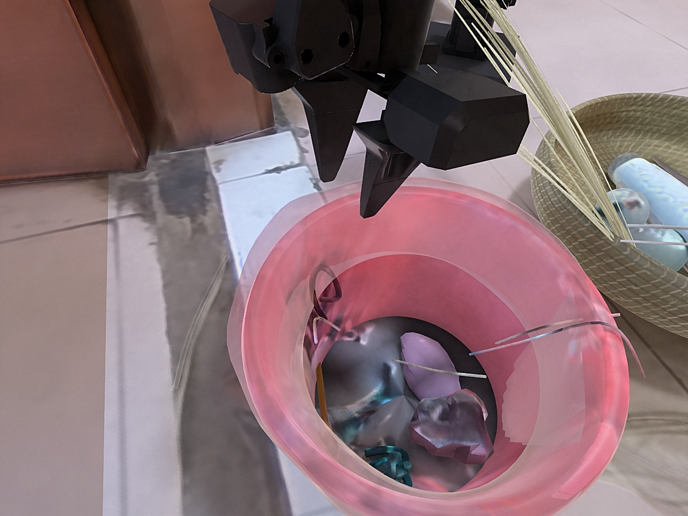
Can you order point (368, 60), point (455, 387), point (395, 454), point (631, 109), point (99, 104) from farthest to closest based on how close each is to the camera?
point (631, 109), point (99, 104), point (455, 387), point (395, 454), point (368, 60)

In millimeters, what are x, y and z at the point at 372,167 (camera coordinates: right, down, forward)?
(16, -52, 237)

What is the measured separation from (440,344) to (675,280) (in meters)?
0.205

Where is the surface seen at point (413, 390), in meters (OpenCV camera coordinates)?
(0.061, 0.116, 0.363)

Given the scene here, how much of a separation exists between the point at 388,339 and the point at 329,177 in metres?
0.177

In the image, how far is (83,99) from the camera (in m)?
0.506

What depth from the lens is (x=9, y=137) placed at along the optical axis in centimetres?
52.8

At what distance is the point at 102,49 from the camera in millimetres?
491

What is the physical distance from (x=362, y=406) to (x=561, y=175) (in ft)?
1.327

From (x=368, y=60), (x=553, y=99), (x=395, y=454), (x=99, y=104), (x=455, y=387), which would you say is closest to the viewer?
(x=368, y=60)

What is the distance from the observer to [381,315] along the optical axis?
413mm

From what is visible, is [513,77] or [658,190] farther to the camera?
[658,190]

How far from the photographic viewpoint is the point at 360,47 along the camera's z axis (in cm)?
19.3

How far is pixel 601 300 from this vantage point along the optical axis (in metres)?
0.254

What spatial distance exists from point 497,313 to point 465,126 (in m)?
0.216

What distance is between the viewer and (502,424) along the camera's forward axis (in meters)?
0.341

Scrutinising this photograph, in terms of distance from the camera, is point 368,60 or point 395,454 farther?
point 395,454

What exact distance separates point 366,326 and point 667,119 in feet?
1.700

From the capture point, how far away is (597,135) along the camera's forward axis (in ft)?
1.899

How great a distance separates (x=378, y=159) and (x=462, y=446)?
0.695 ft

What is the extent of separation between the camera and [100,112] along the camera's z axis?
0.522 metres

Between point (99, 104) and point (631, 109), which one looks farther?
point (631, 109)

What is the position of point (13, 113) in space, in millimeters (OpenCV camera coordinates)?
(-404, -176, 506)
